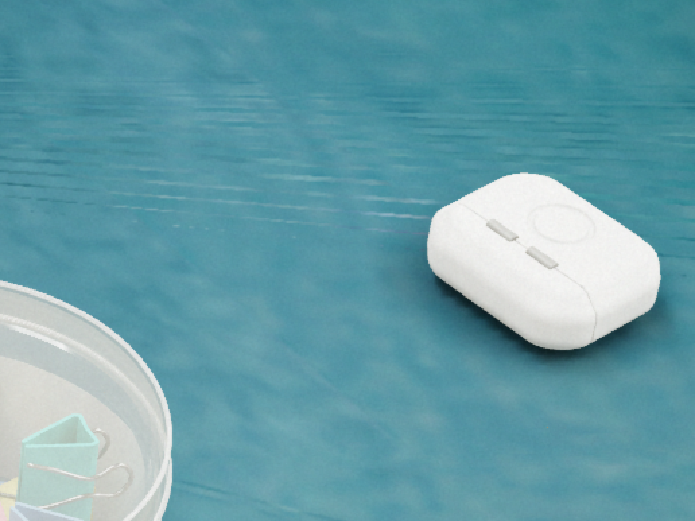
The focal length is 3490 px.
[INFO] the white earbud case at (548, 300) aperture needed: 5.5 centimetres
